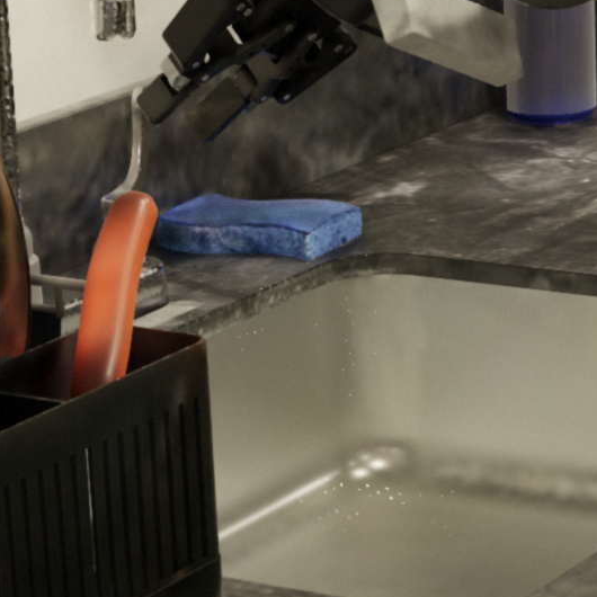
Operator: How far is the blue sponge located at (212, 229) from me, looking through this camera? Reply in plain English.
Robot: That's 2.12 m.
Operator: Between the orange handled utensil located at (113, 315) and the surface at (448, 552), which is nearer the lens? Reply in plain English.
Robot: The orange handled utensil located at (113, 315) is nearer.
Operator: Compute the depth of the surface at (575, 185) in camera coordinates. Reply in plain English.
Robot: About 2.26 m.
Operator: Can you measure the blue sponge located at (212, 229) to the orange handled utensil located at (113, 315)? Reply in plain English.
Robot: About 0.74 m apart.
